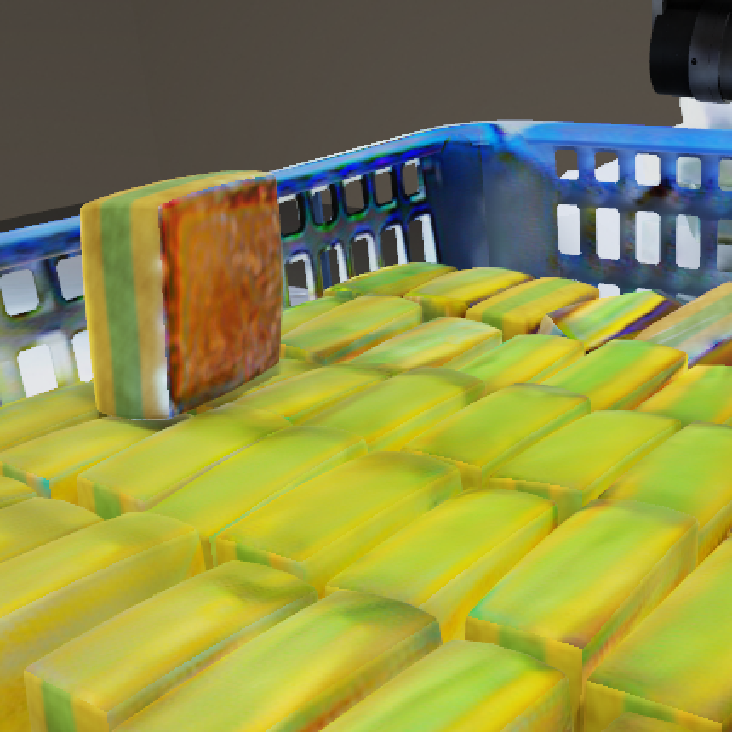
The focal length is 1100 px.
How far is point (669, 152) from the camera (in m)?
0.589
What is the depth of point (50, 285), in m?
0.437
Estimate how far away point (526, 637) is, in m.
0.262
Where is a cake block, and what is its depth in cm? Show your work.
Location: (222, 278)
Opposite edges: (176, 178), (193, 410)
Size in pixels = √((193 − 176)² + (410 − 178)²) = 233 px
Physical size ≈ 8.1 cm
Depth = focal length × physical size ÷ size in pixels = 1100 × 8.1 ÷ 233 = 38.2 cm
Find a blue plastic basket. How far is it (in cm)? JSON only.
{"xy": [472, 203], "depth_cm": 64.7}
